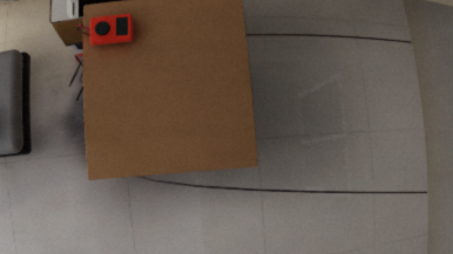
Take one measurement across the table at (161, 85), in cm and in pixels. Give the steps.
Actual span ≈ 50.9 cm
Edges: (83, 92), (251, 78)
Span in the image = √((251 − 83)² + (92 − 78)²) = 169 px
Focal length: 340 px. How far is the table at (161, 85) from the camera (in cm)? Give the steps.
Distance from the camera = focal length × actual span ÷ span in the image = 340 × 50.9 ÷ 169 = 102.4 cm
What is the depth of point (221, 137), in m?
1.013
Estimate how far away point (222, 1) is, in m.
1.009
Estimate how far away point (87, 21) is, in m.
0.962
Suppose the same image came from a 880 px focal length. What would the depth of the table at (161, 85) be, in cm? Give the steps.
Distance from the camera = focal length × actual span ÷ span in the image = 880 × 50.9 ÷ 169 = 265.0 cm
